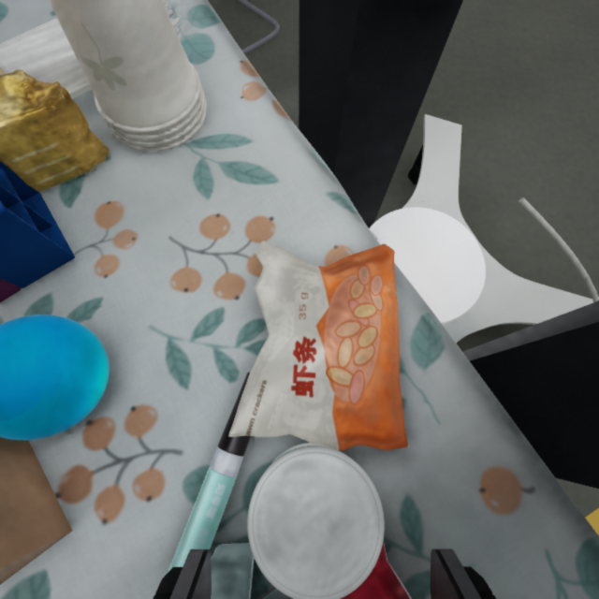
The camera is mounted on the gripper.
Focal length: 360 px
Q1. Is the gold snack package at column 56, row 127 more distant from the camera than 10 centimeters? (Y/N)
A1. Y.

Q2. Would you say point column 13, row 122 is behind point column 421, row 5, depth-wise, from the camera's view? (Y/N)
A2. N.

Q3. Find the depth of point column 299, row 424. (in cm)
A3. 19.3 centimeters.

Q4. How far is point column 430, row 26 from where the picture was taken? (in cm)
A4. 42.0 centimeters.

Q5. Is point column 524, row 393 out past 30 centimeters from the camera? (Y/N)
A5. Y.

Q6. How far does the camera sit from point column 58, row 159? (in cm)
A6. 23.7 centimeters.

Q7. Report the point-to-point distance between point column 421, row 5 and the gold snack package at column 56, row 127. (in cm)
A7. 39.2 centimeters.

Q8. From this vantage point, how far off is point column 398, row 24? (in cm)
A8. 39.8 centimeters.

